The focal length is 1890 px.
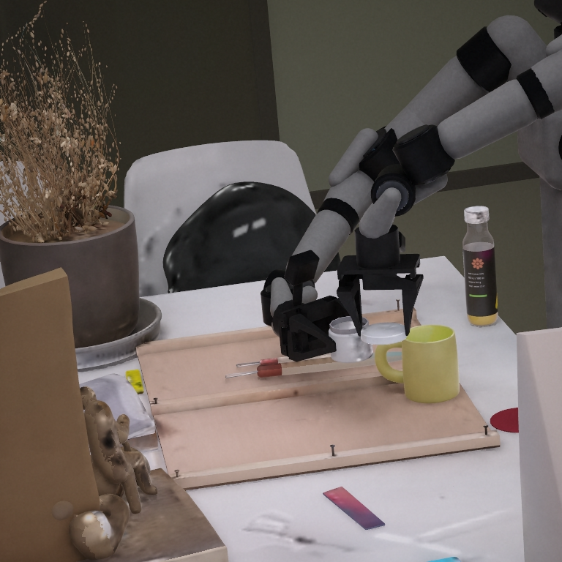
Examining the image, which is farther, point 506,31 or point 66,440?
point 506,31

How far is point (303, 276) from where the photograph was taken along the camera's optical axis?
2692 mm

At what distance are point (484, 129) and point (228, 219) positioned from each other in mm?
1493

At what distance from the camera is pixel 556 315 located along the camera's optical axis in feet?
9.539

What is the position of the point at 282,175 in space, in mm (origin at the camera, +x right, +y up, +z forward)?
(4, 222, 3996)

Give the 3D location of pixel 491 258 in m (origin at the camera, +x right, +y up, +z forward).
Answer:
(0.334, 0.035, 2.998)

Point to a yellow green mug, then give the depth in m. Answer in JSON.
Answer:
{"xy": [437, 383], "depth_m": 2.714}

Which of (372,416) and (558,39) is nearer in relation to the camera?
(558,39)

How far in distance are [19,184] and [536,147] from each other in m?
0.817

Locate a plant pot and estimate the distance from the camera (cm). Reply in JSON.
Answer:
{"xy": [25, 241], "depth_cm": 306.0}

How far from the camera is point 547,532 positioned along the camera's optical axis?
6.602 ft

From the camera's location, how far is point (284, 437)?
104.42 inches

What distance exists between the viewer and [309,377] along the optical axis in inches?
113.00

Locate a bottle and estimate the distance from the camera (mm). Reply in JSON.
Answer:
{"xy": [476, 235], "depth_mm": 2986}

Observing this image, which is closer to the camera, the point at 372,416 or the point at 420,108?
the point at 372,416

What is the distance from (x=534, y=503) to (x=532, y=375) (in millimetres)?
148

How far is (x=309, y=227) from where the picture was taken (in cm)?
291.8

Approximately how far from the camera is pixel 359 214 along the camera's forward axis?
115.78 inches

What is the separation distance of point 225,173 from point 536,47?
1.219 meters

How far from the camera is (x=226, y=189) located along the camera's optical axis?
387.3cm
